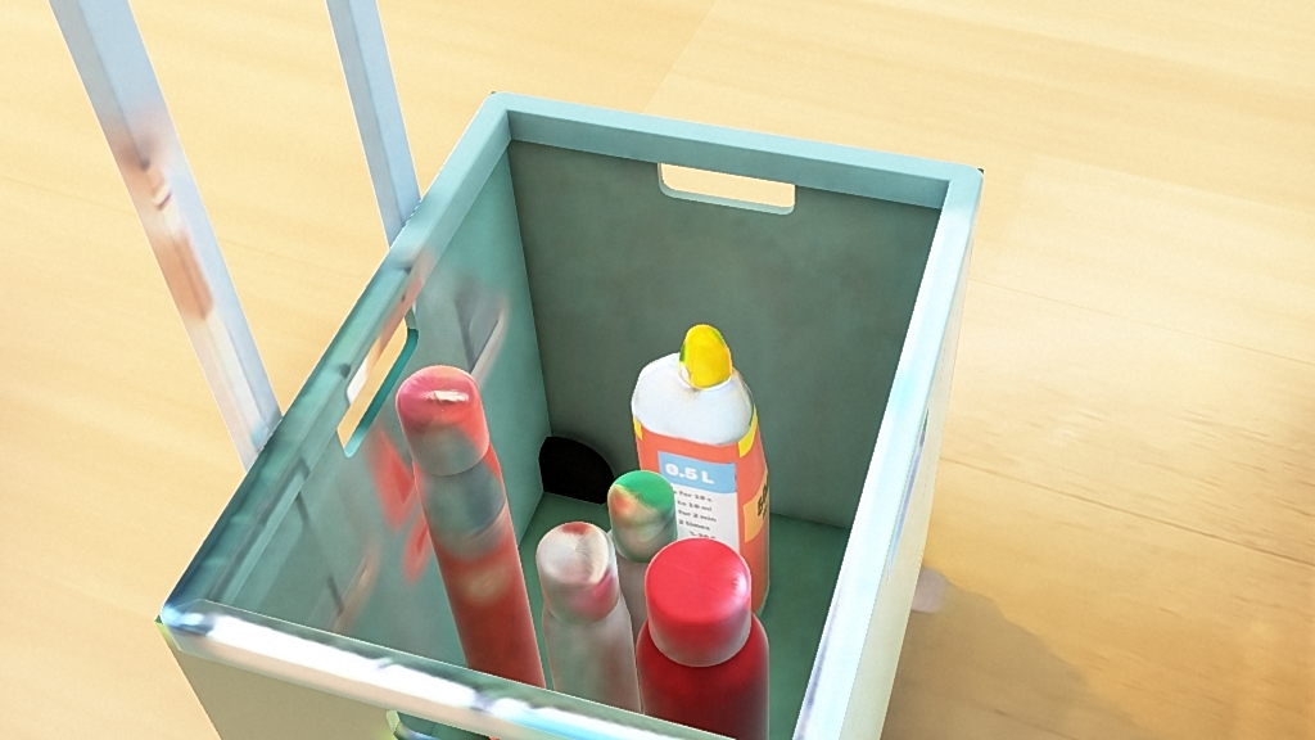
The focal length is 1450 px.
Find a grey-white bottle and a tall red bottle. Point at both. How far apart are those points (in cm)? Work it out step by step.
Grey-white bottle: pixel (595, 655), depth ≈ 83.0 cm
Tall red bottle: pixel (474, 569), depth ≈ 79.4 cm
Difference across the image ≈ 8.4 cm
Depth difference = 83.0 - 79.4 = 3.6 cm
Distance = √(difference across the image² + depth difference²) = √(8.4² + 3.6²) = 9.1 cm
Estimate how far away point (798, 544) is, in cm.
104.9
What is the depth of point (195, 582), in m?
0.632
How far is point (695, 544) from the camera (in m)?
0.731
